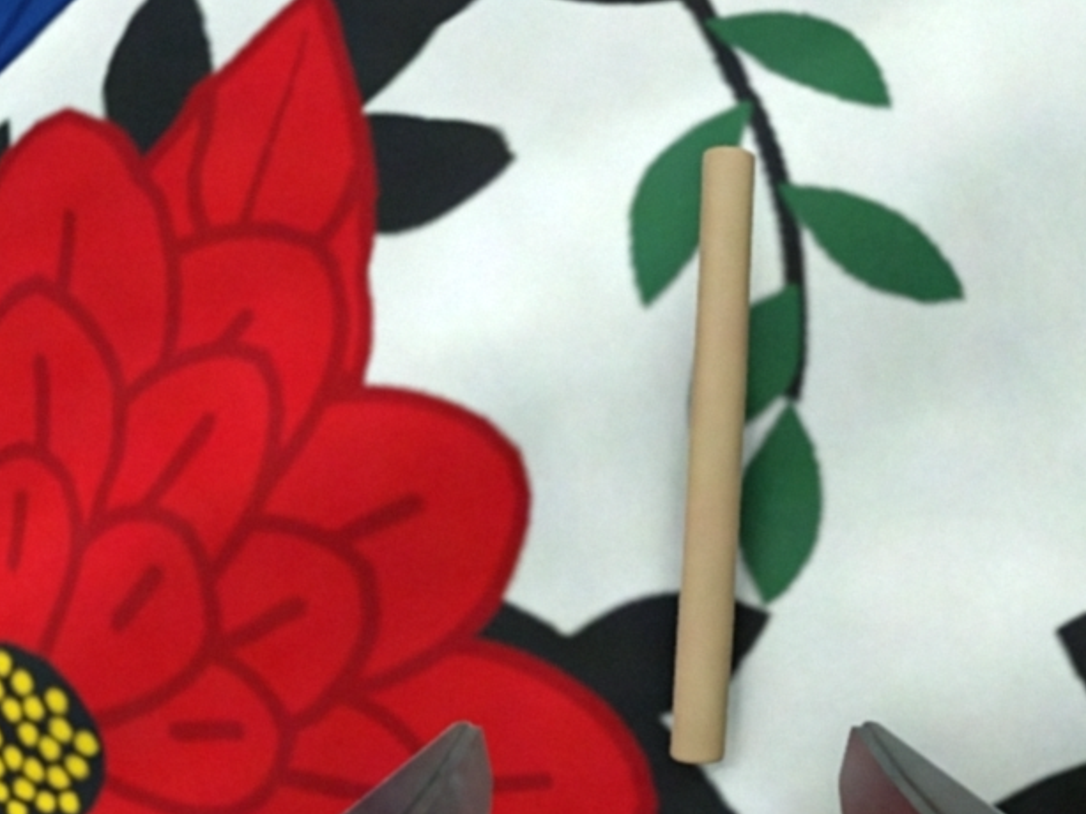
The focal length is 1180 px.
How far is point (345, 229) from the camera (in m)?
0.176
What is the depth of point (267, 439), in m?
0.168
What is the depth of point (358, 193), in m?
0.176
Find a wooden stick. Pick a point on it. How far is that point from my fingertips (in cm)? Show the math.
Where the fingertips would meet: pixel (666, 751), depth ≈ 11.8 cm
Wooden stick: pixel (704, 691), depth ≈ 16.2 cm
Forward = object depth − fingertip depth = 16.2 − 11.8 = 4.4 cm
Right of the fingertips ≈ 0.6 cm
Down from the fingertips ≈ 0.4 cm
Straight-line distance = √(forward² + right² + down²) = √(4.4² + 0.6² + 0.4²) = 4.5 cm
